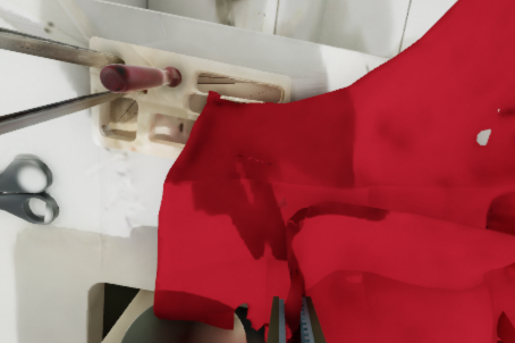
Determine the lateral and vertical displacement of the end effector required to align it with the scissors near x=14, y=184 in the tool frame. It's 21 cm left and 8 cm up.
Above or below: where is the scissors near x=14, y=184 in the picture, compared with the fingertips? In the picture, the scissors near x=14, y=184 is above the fingertips.
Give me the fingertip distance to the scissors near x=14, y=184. I'd put it at 23 cm.
